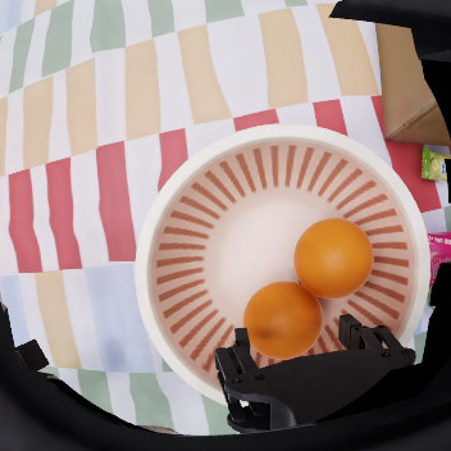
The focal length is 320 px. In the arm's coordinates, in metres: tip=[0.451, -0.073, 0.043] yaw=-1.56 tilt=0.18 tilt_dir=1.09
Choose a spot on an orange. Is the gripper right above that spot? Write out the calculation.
Orange: pixel (279, 329)
Going straight down, the gripper lands at: (294, 330)
Error right in the image ≈ -0.010 m
Error up in the image ≈ 0.001 m
Image right, in the arm's axes = (cos(yaw), sin(yaw)) = (cos(-1.56), sin(-1.56)) = (0.011, -1.000)
Image up, in the arm's axes = (-sin(yaw), cos(yaw)) = (1.000, 0.011)
Move = error right × image right + error up × image up = -0.010 × (0.011, -1.000) + 0.001 × (1.000, 0.011) = (0.001, 0.010) m
New position = tip + move = (0.451, -0.073) + (0.001, 0.010) = (0.452, -0.063) m
Length of the move = √(0.001² + 0.010²) = 0.010 m
Lined up (within 0.02 m)? 0.010 < 0.02, so yes
